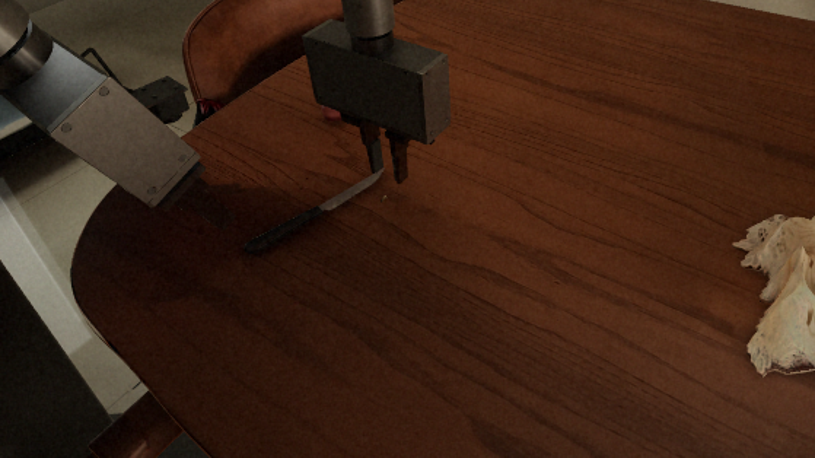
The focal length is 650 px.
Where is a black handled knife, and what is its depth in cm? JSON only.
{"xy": [251, 245], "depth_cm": 69.9}
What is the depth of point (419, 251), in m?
0.698
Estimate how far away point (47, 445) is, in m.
0.862
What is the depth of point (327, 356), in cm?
59.8
